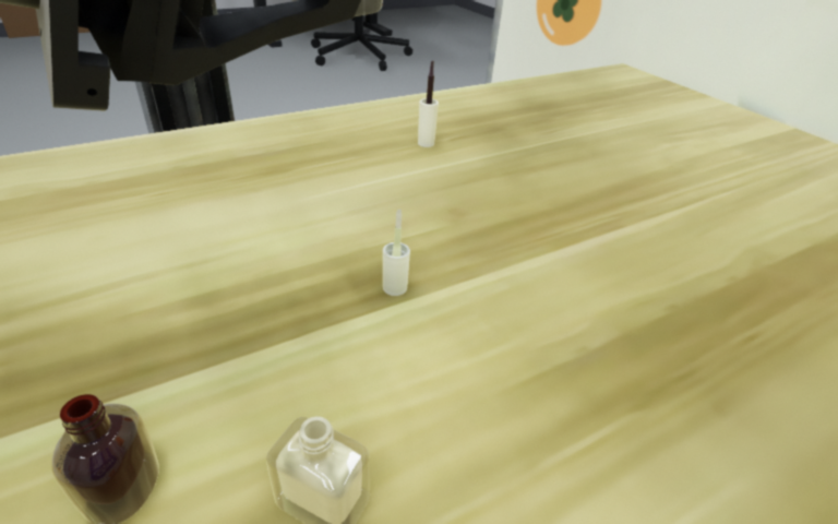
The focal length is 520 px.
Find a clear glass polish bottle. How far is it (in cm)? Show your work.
Position in the image: (324, 471)
Edges: (268, 470), (369, 470)
Span in pixels = 369 - 268 = 101 px
Actual span ~ 3.7 cm
Depth = focal length * actual span / span in pixels = 520 * 3.7 / 101 = 19.0 cm
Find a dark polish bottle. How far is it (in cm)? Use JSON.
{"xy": [95, 479], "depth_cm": 17.9}
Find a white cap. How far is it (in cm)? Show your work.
Position in the image: (430, 120)
Edges: (426, 147), (430, 65)
Span in pixels = sqrt((430 - 426)**2 + (147 - 65)**2) = 82 px
Actual span ~ 7.2 cm
Depth = focal length * actual span / span in pixels = 520 * 7.2 / 82 = 45.7 cm
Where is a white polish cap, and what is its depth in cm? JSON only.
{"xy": [399, 269], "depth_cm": 30.1}
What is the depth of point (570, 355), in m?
0.283
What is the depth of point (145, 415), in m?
0.238
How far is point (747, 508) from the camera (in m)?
0.218
